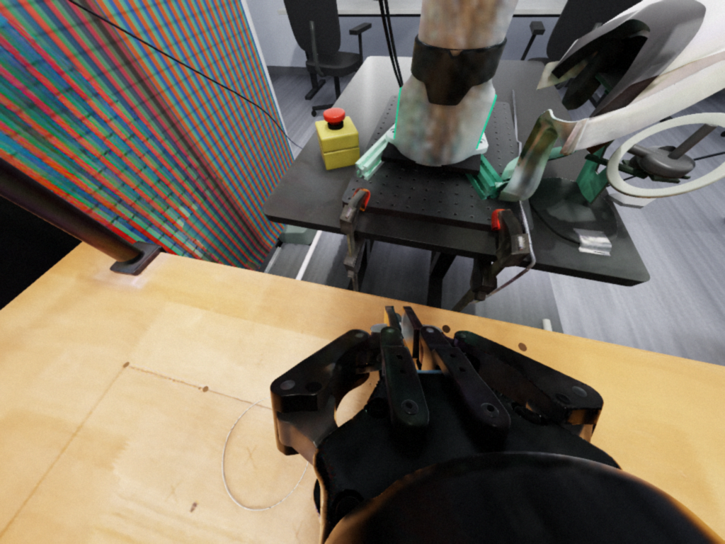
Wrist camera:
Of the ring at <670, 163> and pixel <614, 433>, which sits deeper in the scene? ring at <670, 163>
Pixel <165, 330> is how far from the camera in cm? 25.3
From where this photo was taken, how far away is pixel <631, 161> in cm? 31.5
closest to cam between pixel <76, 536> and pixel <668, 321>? pixel <76, 536>
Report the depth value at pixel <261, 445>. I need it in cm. 19.2
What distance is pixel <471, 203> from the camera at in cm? 35.1
